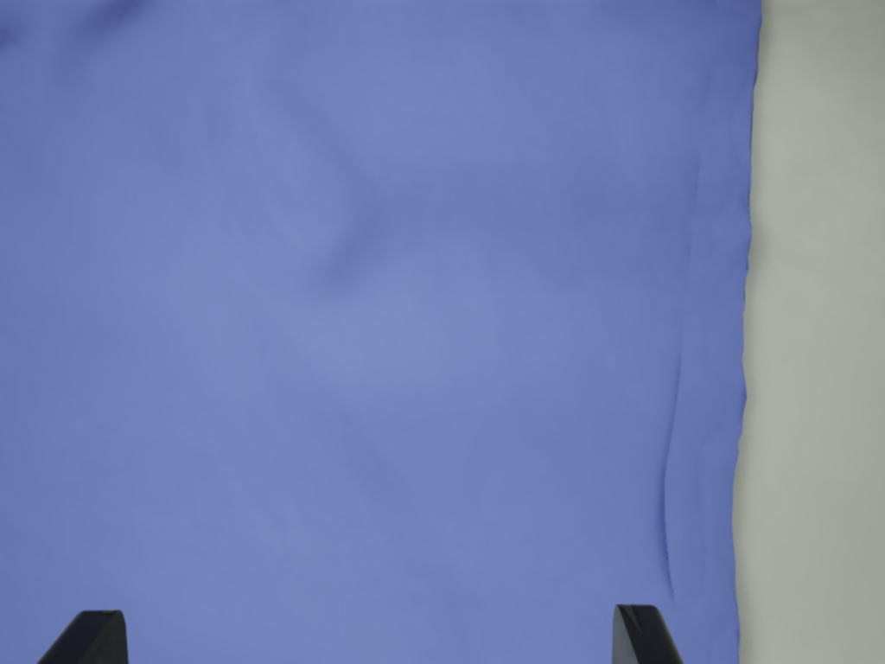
In the tool frame, the spot at 523,316 is offset from the fingertips by 1.5 inches to the right, 0.8 inches up and 8.0 inches forward.
Depth-wise, along the approach, the spot at 342,32 lies in front of the fingers by 11.2 inches.
Using the gripper's own axes, the move from the fingertips to the spot at 537,360 is 1.7 inches to the right, 0.2 inches up and 7.6 inches forward.
In the photo, the spot at 342,32 is found to the left of the gripper.
In the camera picture, the vertical way to aim at the spot at 342,32 is up.
